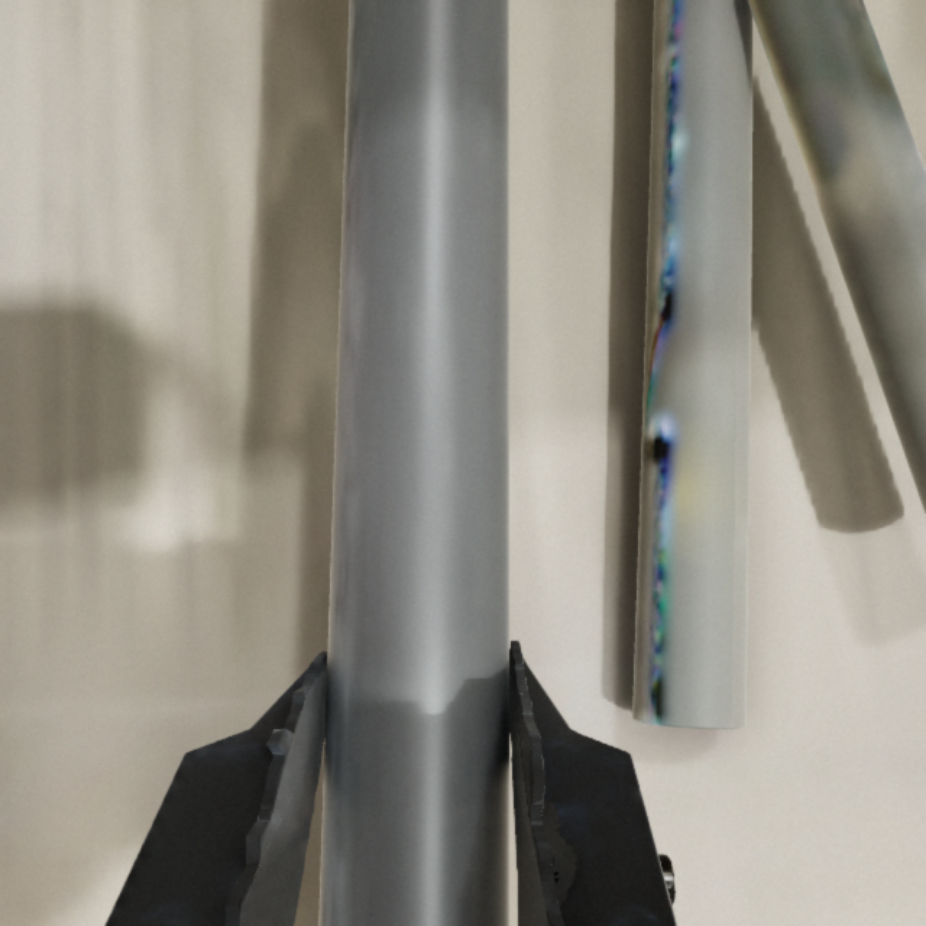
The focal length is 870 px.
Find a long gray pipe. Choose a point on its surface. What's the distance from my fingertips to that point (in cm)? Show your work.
Where the fingertips would meet: pixel (421, 657), depth ≈ 13.8 cm
Long gray pipe: pixel (452, 463), depth ≈ 12.2 cm
Ahead = object depth − fingertip depth = 12.2 − 13.8 = -1.6 cm
Right of the fingertips ≈ 0.5 cm
Down from the fingertips ≈ -3.1 cm
Straight-line distance = √(ahead² + right² + down²) = √((-1.6)² + 0.5² + (-3.1)²) = 3.5 cm
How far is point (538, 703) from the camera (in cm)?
11.5
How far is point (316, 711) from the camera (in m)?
0.120
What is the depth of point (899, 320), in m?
0.180
